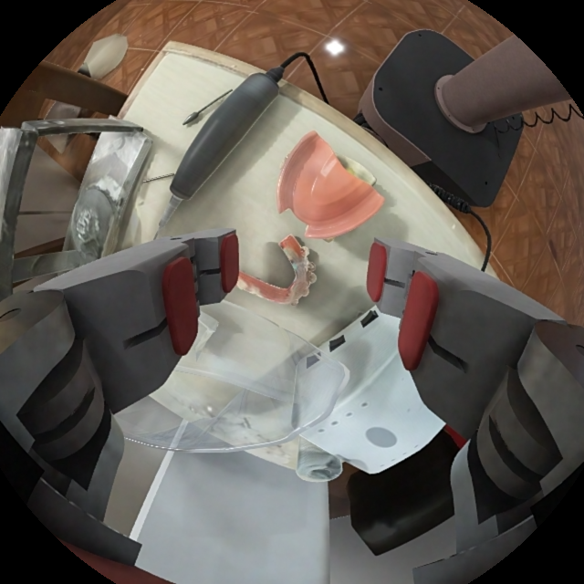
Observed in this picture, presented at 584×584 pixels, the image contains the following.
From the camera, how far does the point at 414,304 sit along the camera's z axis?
0.068 metres

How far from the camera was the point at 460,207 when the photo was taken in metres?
0.192

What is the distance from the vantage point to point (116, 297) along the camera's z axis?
4.4 cm

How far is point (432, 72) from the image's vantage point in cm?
36.6

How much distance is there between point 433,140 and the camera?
0.450m

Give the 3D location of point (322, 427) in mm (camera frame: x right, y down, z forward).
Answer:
(20, 89, 136)

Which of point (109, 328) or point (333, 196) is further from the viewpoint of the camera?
point (333, 196)

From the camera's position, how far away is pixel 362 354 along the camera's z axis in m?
0.151

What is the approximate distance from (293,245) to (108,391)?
14.5cm

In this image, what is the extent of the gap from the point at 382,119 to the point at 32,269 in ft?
2.259

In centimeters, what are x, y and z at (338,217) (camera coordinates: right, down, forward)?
(2.7, -4.4, 13.1)

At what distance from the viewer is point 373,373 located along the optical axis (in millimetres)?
130

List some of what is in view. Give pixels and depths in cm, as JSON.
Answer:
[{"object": "pink denture", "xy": [274, 294], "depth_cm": 18.2}, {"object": "grey rotary handpiece", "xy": [187, 175], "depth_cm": 13.8}]

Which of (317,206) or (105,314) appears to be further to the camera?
(317,206)

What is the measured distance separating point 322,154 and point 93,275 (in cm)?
12.1

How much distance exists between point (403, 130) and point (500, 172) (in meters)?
0.356

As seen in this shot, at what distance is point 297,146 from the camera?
111mm

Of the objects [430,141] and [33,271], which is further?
[430,141]
